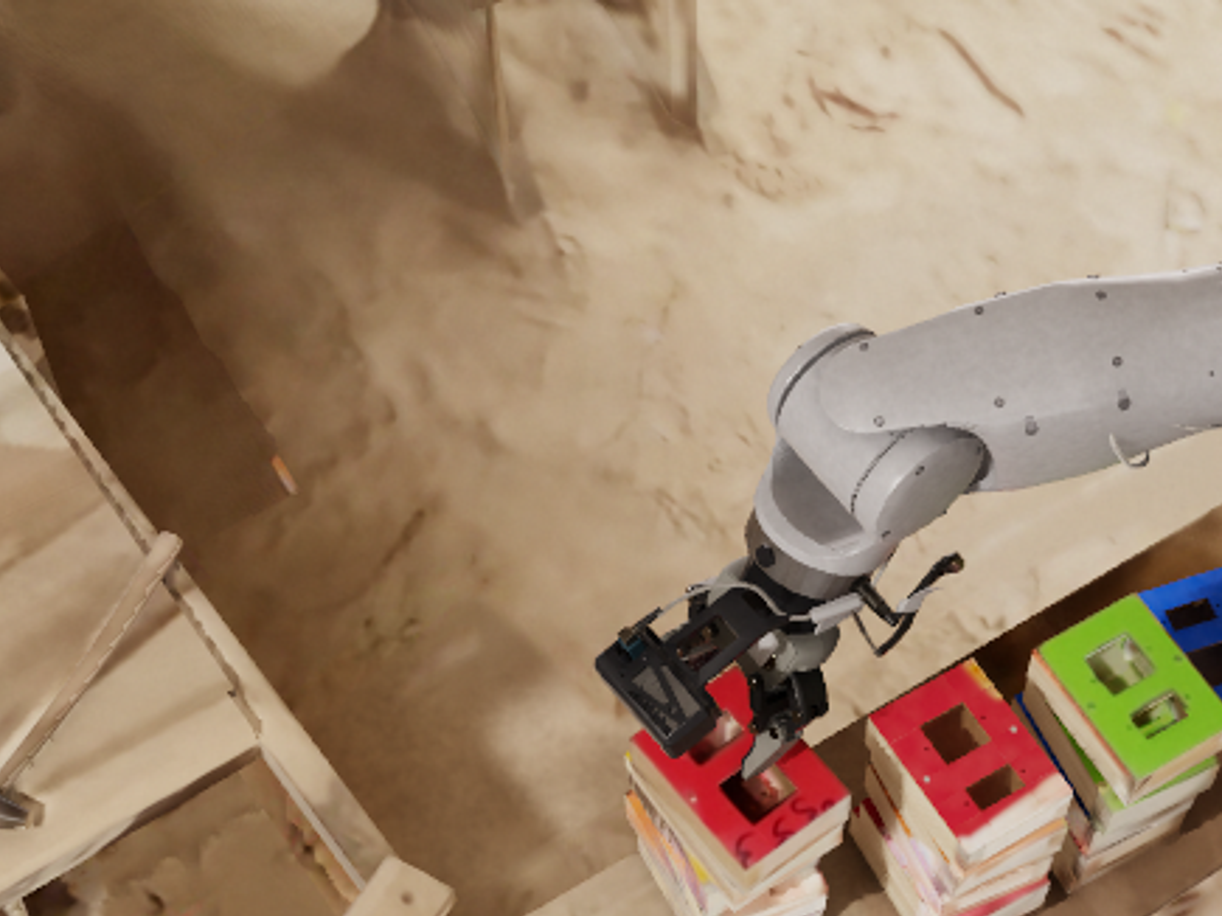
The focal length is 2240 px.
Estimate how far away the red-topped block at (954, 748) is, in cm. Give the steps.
Physical size: about 11.7 cm
Edge pixels: (914, 691), (1022, 842)
Apparent size = sqrt((1022 - 914)^2 + (842 - 691)^2) = 186 px
Depth = focal length * physical size / apparent size = 2240 * 11.7 / 186 = 140.9 cm
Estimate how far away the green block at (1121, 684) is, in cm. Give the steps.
Physical size: about 11.7 cm
Edge pixels: (1076, 624), (1186, 769)
Apparent size = sqrt((1186 - 1076)^2 + (769 - 624)^2) = 182 px
Depth = focal length * physical size / apparent size = 2240 * 11.7 / 182 = 144.0 cm
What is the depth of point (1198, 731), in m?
1.417
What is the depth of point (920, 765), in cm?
139.1
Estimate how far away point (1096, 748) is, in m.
1.426
